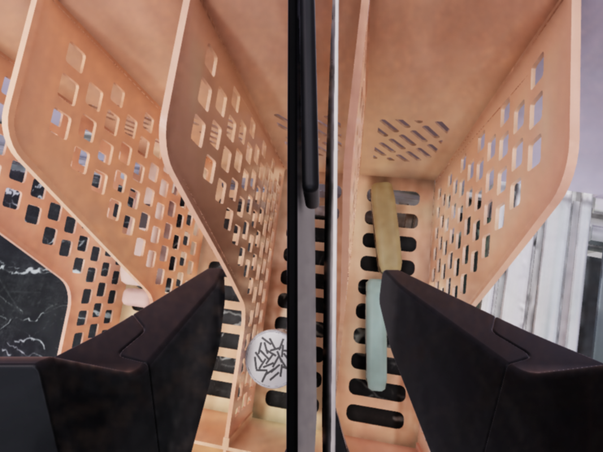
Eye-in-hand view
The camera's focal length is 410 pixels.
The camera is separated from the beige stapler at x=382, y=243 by 39.6 centimetres.
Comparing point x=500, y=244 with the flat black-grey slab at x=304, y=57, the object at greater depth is point x=500, y=244.
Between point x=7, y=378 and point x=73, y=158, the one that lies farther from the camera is point x=73, y=158.
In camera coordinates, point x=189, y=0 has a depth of 18.4 centimetres.
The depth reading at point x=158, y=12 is 20.9 centimetres.
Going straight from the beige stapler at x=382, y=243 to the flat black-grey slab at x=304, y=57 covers 29.0 centimetres.
